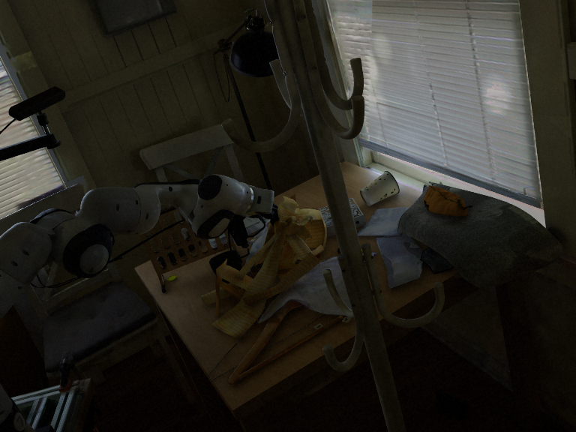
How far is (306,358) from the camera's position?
4.982 ft

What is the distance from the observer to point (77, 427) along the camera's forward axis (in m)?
1.551

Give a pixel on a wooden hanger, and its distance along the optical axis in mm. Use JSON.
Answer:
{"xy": [238, 372], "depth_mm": 1526}

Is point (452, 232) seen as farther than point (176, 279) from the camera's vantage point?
No

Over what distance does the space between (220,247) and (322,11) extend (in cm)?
89.1

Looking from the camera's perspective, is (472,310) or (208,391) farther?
(208,391)

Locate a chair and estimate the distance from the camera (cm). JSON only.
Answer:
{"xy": [159, 160], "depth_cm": 279.3}

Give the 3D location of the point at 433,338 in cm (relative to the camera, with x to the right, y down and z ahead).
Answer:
(58.8, 49.4, 255.1)

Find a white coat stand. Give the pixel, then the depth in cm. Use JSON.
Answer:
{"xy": [298, 41], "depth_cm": 98.0}

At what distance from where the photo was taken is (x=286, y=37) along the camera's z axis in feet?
3.220

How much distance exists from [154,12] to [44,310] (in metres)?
1.317

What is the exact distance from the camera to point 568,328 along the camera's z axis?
180.4 cm

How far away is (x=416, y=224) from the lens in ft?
5.803

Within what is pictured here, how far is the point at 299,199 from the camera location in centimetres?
228.5

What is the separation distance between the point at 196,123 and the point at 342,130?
200.3 centimetres

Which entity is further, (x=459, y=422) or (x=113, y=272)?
(x=113, y=272)

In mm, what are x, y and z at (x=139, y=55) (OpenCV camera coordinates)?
(-628, -683, 2685)

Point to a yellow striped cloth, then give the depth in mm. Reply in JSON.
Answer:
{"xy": [303, 225], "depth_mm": 1768}

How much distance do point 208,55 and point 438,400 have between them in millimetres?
1729

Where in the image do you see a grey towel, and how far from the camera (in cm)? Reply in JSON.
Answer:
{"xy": [487, 248], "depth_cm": 159.7}

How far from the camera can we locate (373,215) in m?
2.021

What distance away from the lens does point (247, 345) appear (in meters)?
1.631
